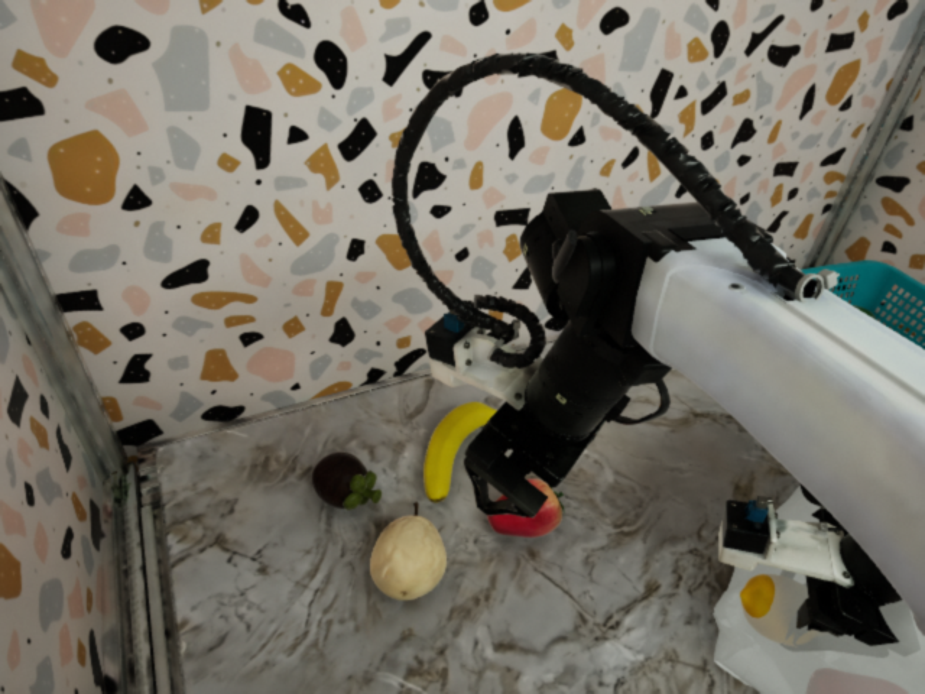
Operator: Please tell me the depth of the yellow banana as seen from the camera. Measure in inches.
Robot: Looks like 25.9 inches.
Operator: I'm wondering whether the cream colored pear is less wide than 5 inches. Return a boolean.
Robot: True
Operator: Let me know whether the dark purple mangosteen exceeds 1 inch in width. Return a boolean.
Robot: True
